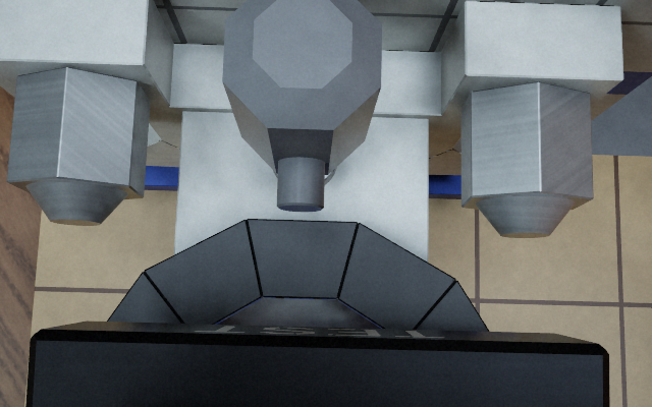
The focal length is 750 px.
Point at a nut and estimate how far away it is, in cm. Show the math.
Pixel: (108, 116)
Endpoints: (71, 224), (86, 70)
Span in pixels = sqrt((86 - 71)**2 + (224 - 70)**2) = 155 px
Actual span ~ 2.8 cm
Depth = focal length * actual span / span in pixels = 750 * 2.8 / 155 = 13.5 cm
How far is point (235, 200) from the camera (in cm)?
15.5
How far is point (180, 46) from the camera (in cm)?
15.7
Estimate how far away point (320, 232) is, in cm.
15.1
